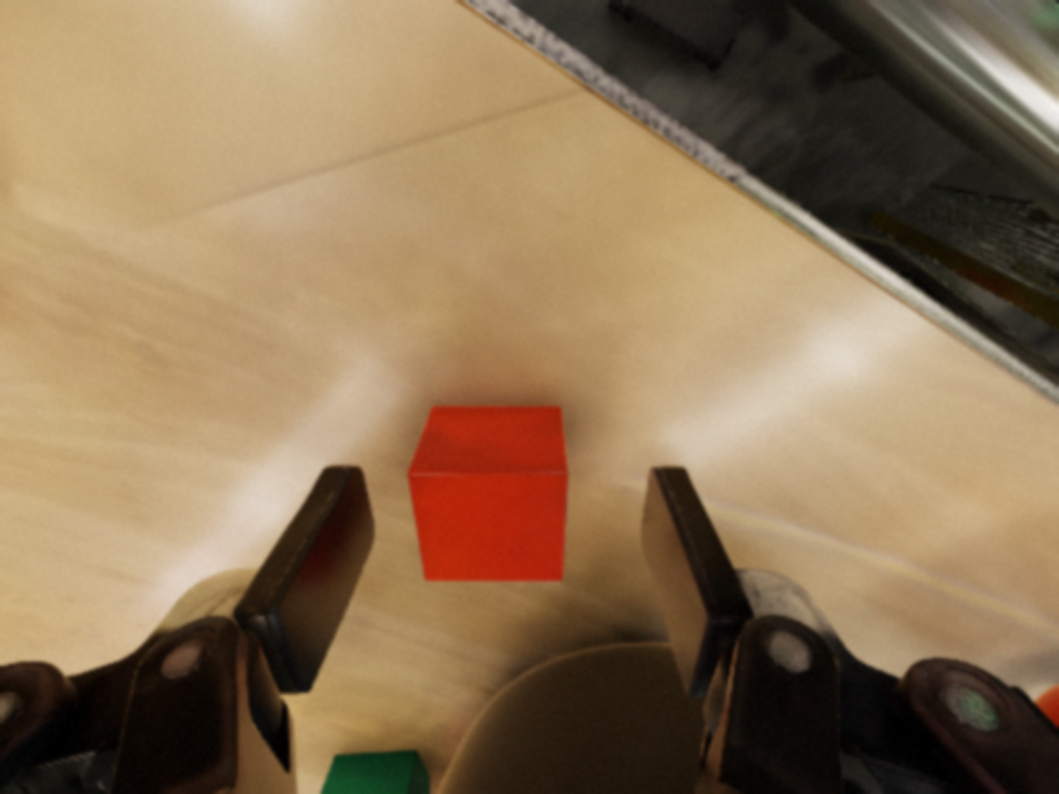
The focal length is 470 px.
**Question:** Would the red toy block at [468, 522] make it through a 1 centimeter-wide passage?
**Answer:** No.

